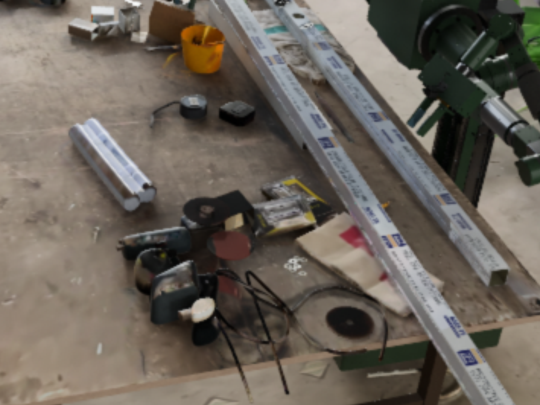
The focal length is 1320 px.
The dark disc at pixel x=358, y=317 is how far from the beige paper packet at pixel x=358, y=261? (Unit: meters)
0.18
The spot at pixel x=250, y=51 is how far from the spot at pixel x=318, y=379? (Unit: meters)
0.99
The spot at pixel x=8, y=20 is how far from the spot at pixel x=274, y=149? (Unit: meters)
0.92
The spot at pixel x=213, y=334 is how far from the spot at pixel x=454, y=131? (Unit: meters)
1.37
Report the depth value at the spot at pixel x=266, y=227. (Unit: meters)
2.97
